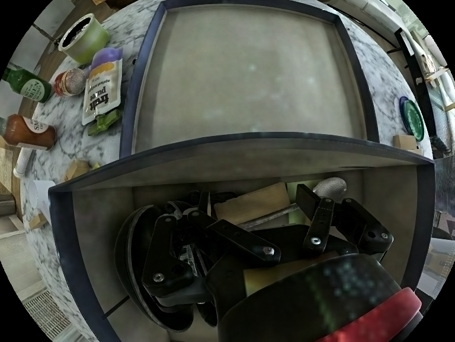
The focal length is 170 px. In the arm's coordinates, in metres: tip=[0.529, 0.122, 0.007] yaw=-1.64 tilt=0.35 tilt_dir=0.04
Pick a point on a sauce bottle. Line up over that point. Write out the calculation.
Sauce bottle: pixel (44, 137)
Spot straight below the gripper: (251, 190)
Offset right in the picture ≈ -0.326 m
Offset up in the picture ≈ 0.097 m
Picture right, in the arm's axes = (cos(yaw), sin(yaw)) = (cos(-1.64), sin(-1.64)) = (-0.069, -0.998)
Picture up, in the arm's axes = (-sin(yaw), cos(yaw)) = (0.998, -0.069)
Move = offset right * picture right + offset up * picture up = -0.326 * (-0.069, -0.998) + 0.097 * (0.998, -0.069) = (0.119, 0.319) m
Goal = tip + move = (0.529, 0.122) + (0.119, 0.319) = (0.648, 0.441) m
Length of the move = sqrt(0.119^2 + 0.319^2) = 0.340 m
Lined up to begin with (within 0.02 m)? 0.340 >= 0.02, so no
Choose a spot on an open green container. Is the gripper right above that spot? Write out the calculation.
Open green container: pixel (90, 42)
Spot straight below the gripper: (251, 190)
Offset right in the picture ≈ -0.242 m
Offset up in the picture ≈ 0.252 m
Picture right, in the arm's axes = (cos(yaw), sin(yaw)) = (cos(-1.64), sin(-1.64)) = (-0.069, -0.998)
Picture up, in the arm's axes = (-sin(yaw), cos(yaw)) = (0.998, -0.069)
Move = offset right * picture right + offset up * picture up = -0.242 * (-0.069, -0.998) + 0.252 * (0.998, -0.069) = (0.268, 0.224) m
Goal = tip + move = (0.529, 0.122) + (0.268, 0.224) = (0.797, 0.346) m
Length of the move = sqrt(0.268^2 + 0.224^2) = 0.349 m
Lined up (within 0.02 m)? 0.349 >= 0.02, so no
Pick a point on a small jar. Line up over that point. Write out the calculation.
Small jar: pixel (76, 76)
Spot straight below the gripper: (251, 190)
Offset right in the picture ≈ -0.254 m
Offset up in the picture ≈ 0.186 m
Picture right, in the arm's axes = (cos(yaw), sin(yaw)) = (cos(-1.64), sin(-1.64)) = (-0.069, -0.998)
Picture up, in the arm's axes = (-sin(yaw), cos(yaw)) = (0.998, -0.069)
Move = offset right * picture right + offset up * picture up = -0.254 * (-0.069, -0.998) + 0.186 * (0.998, -0.069) = (0.203, 0.241) m
Goal = tip + move = (0.529, 0.122) + (0.203, 0.241) = (0.732, 0.363) m
Length of the move = sqrt(0.203^2 + 0.241^2) = 0.315 m
Lined up to begin with (within 0.02 m)? 0.315 >= 0.02, so no
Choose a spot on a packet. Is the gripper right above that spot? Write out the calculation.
Packet: pixel (96, 103)
Spot straight below the gripper: (251, 190)
Offset right in the picture ≈ -0.197 m
Offset up in the picture ≈ 0.126 m
Picture right, in the arm's axes = (cos(yaw), sin(yaw)) = (cos(-1.64), sin(-1.64)) = (-0.069, -0.998)
Picture up, in the arm's axes = (-sin(yaw), cos(yaw)) = (0.998, -0.069)
Move = offset right * picture right + offset up * picture up = -0.197 * (-0.069, -0.998) + 0.126 * (0.998, -0.069) = (0.139, 0.188) m
Goal = tip + move = (0.529, 0.122) + (0.139, 0.188) = (0.668, 0.310) m
Length of the move = sqrt(0.139^2 + 0.188^2) = 0.234 m
Lined up (within 0.02 m)? 0.234 >= 0.02, so no
